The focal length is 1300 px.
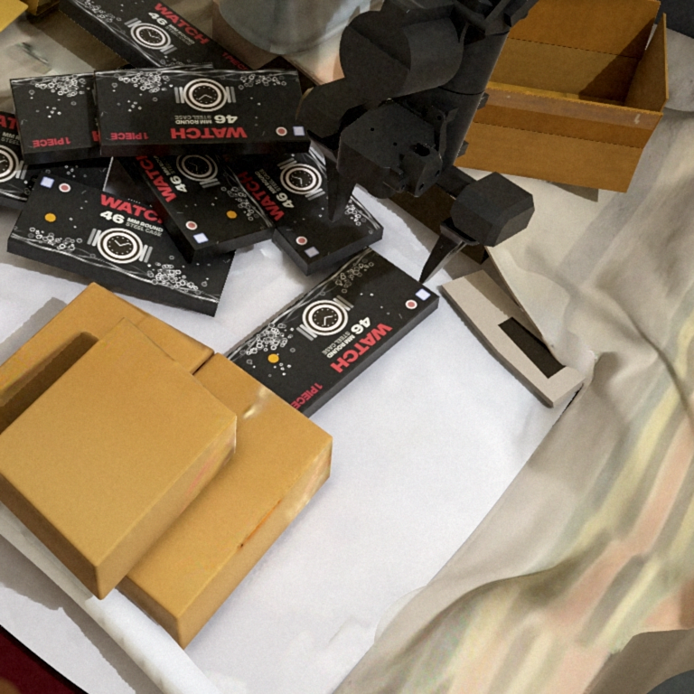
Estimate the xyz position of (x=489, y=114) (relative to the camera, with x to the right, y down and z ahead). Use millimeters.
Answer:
(117, -191, 1067)

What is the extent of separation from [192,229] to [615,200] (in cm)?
38.2

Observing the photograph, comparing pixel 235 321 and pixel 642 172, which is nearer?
pixel 235 321

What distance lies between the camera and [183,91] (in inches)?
44.77

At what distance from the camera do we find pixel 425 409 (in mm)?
1057

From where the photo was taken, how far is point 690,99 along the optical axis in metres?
1.224

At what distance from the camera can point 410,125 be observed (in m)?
0.904

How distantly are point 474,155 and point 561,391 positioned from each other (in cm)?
22.2

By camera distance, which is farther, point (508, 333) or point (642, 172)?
point (642, 172)

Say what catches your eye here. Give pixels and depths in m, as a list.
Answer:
- sealed carton [128, 470]: 0.878 m
- watch box [168, 110]: 1.123 m
- black product box [324, 326]: 1.082 m

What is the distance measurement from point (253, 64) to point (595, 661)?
0.640m

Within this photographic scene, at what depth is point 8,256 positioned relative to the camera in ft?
3.685

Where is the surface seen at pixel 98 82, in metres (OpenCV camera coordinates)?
(-0.215, -0.229, 1.125)

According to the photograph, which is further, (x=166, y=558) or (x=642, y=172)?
(x=642, y=172)

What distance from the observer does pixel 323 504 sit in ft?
3.290

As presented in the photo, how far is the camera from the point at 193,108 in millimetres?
1129

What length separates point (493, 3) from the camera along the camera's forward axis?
88.5cm

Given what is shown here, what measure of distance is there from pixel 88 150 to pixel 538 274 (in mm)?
398
